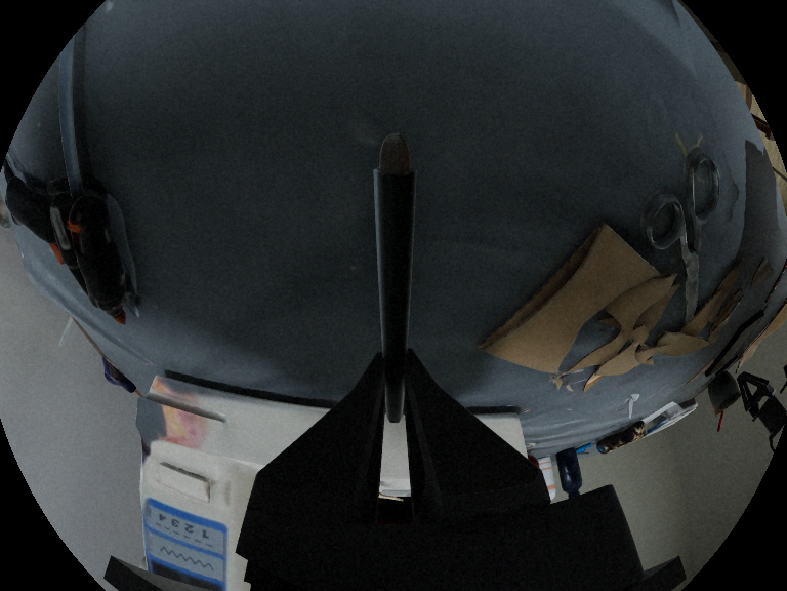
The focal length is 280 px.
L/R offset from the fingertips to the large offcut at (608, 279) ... right: 11 cm
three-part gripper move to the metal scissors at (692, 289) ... right: 22 cm, up: 2 cm, forward: 3 cm
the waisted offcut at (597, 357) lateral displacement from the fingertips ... right: 17 cm
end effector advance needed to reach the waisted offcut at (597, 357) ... 5 cm
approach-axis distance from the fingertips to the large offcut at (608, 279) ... 2 cm
